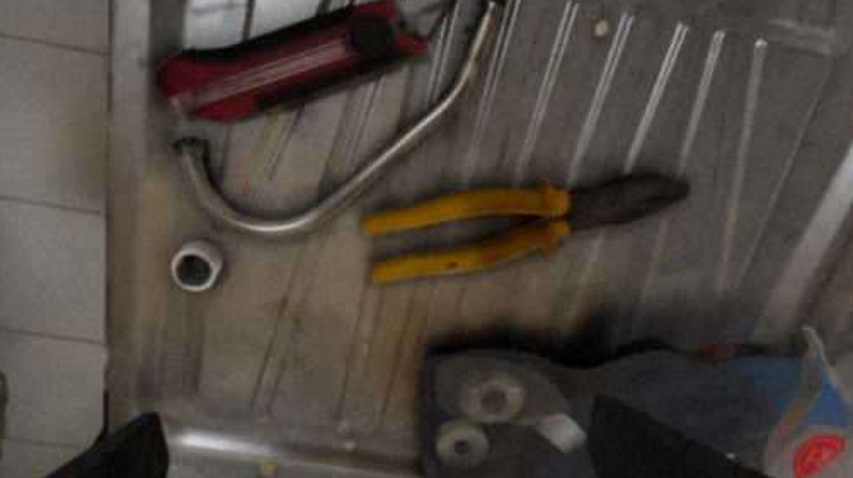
For my lab report, what is the width of the small white ring?
a: 3 cm b: 6 cm
a
Report the depth value at the curved metal spout pipe.
a: 30 cm b: 43 cm c: 61 cm d: 86 cm
a
